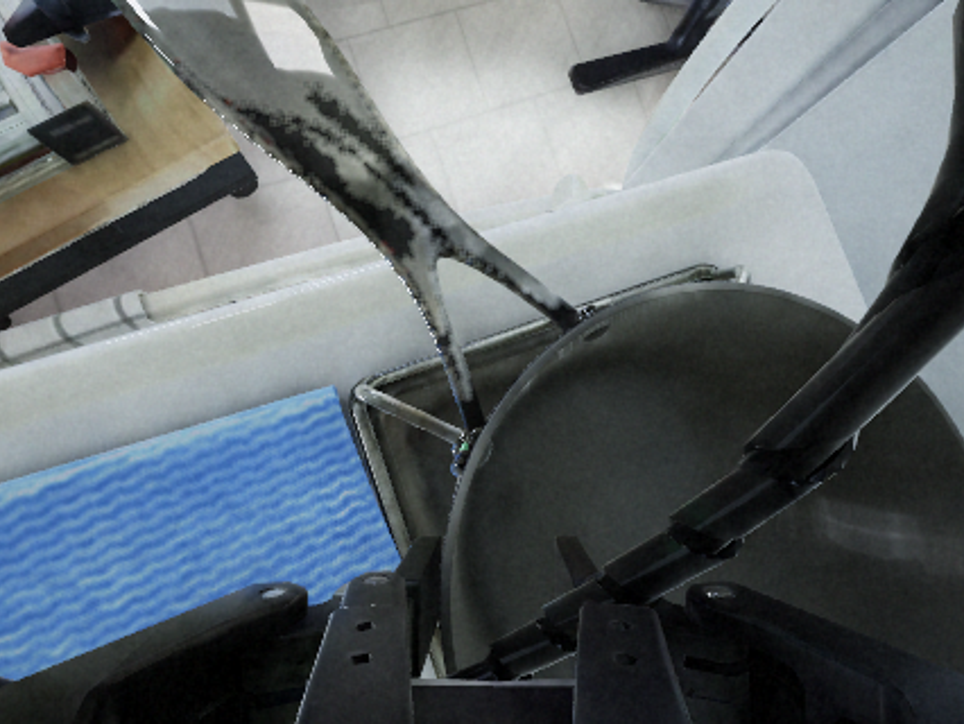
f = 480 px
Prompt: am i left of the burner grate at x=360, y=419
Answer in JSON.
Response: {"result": false}

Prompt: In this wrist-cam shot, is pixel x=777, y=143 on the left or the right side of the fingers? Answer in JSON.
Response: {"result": "right"}

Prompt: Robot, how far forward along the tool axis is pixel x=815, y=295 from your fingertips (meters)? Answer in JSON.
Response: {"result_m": 0.124}

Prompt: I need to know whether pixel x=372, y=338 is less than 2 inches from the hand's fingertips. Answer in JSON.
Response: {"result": false}

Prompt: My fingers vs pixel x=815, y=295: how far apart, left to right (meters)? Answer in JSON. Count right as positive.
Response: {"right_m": 0.183}

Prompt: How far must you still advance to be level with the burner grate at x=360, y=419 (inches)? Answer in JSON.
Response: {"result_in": 3.4}

